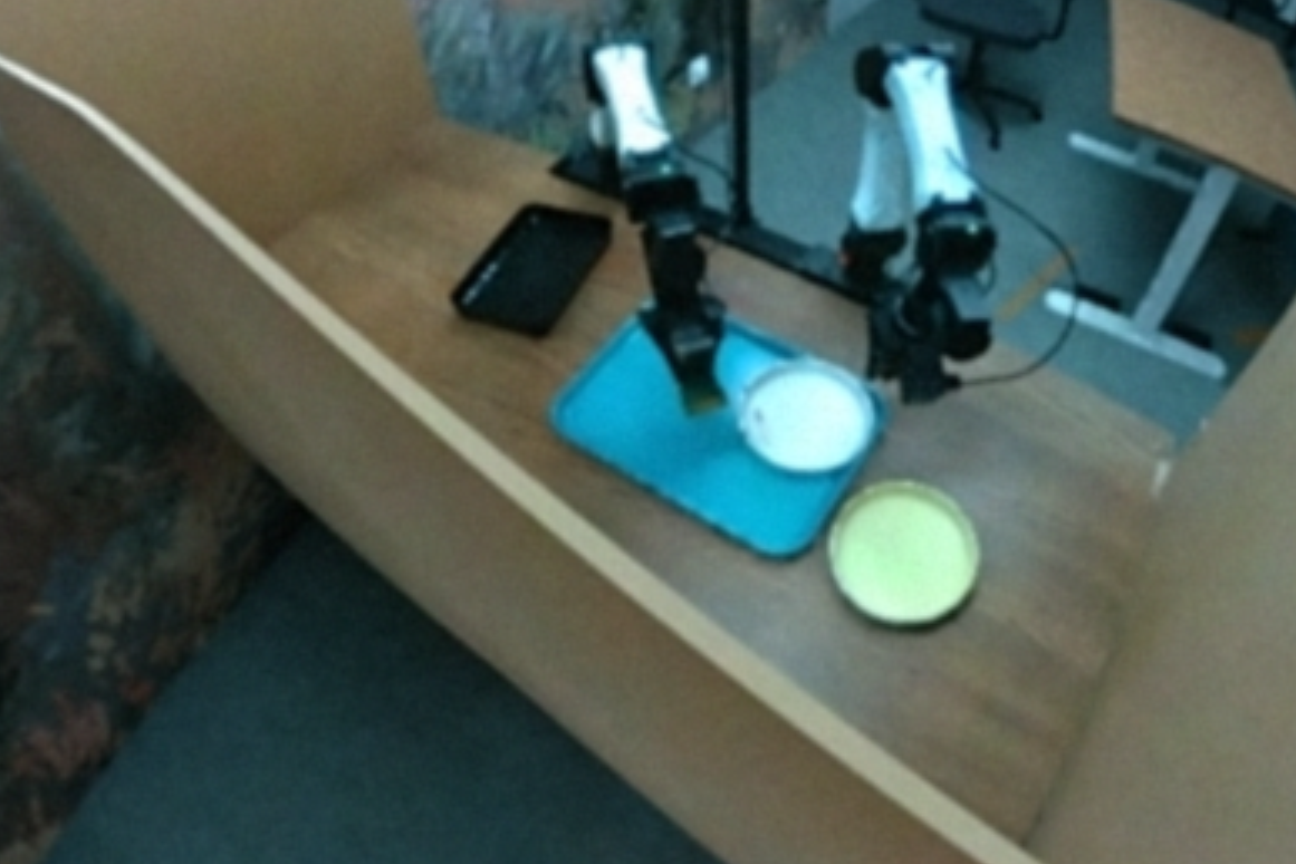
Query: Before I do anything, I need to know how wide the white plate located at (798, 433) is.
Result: 0.186 metres
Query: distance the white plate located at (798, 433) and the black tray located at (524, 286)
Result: 0.521 metres
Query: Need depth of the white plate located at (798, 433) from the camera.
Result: 1.014 metres
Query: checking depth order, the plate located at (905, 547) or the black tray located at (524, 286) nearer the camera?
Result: the plate
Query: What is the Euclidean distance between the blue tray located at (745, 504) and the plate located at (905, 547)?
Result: 0.214 metres
